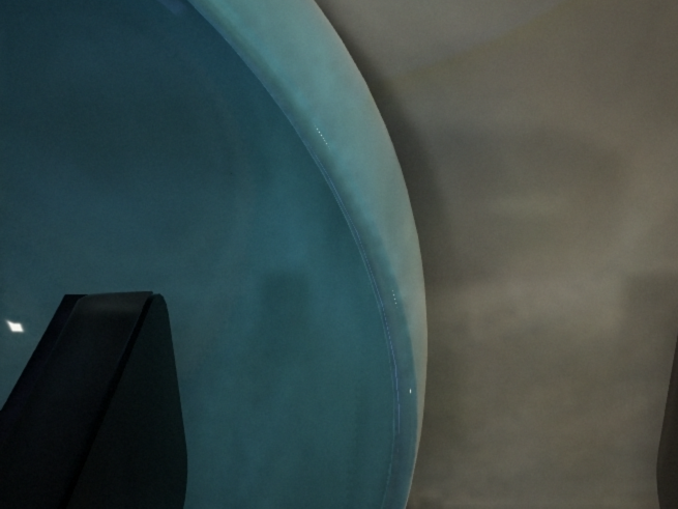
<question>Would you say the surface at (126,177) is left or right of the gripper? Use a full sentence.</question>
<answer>Aligning the TCP with the surface at (126,177) requires a shift to the left.</answer>
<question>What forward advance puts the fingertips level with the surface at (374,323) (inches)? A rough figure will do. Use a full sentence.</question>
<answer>Looking down the gripper's axis, the fingertips are behind the surface at (374,323) by 1 inch.</answer>
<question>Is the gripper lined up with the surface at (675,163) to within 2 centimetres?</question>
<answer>No</answer>
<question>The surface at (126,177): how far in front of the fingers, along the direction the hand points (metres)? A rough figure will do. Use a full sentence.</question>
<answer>Depth-wise, along the approach, the surface at (126,177) lies in front of the fingers by 0.05 metres.</answer>
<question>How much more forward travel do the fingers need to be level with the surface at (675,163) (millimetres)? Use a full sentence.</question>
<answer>In the pointing direction, the distance still to close between the jaws and the surface at (675,163) is 41 millimetres.</answer>
